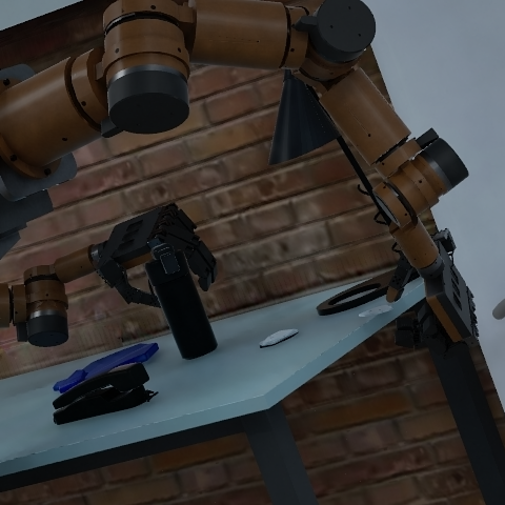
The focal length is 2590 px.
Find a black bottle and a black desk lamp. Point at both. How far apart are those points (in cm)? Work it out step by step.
Black bottle: at (194, 322), depth ≈ 459.8 cm
Black desk lamp: at (298, 123), depth ≈ 452.7 cm
Difference in the image plane ≈ 39.7 cm
Depth difference = 459.8 - 452.7 = 7.1 cm
Distance = √(difference in the image plane² + depth difference²) = √(39.7² + 7.1²) = 40.3 cm
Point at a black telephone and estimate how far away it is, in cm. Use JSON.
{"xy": [135, 374], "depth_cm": 432.5}
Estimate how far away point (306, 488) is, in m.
4.165
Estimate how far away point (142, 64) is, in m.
3.868
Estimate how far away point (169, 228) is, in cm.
477.3
